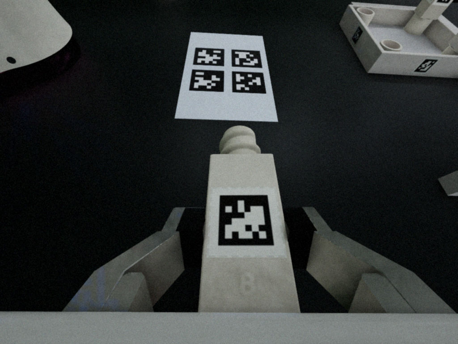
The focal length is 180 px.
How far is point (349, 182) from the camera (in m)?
0.193
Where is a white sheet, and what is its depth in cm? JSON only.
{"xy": [216, 87], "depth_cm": 25.5}
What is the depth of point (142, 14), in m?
0.348
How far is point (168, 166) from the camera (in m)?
0.191
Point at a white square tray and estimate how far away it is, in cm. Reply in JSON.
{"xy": [371, 35], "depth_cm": 28.7}
